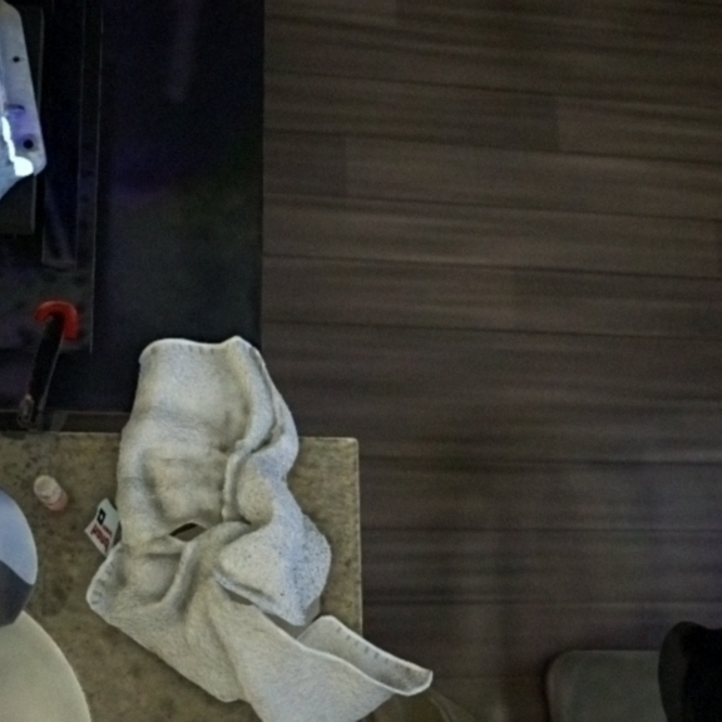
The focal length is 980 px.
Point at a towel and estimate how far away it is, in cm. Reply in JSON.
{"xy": [236, 629], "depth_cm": 75.0}
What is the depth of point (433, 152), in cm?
191.6
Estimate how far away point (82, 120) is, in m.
0.896
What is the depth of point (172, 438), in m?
0.807
